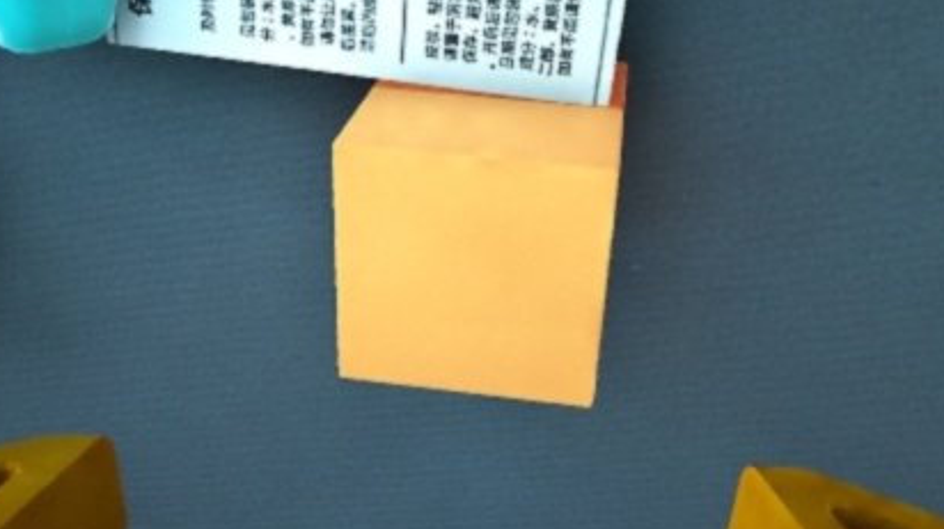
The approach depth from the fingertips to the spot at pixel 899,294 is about 6.7 centimetres.
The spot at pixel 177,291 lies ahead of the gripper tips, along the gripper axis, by 8.3 centimetres.
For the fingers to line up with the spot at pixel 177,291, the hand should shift 4.9 centimetres to the left.
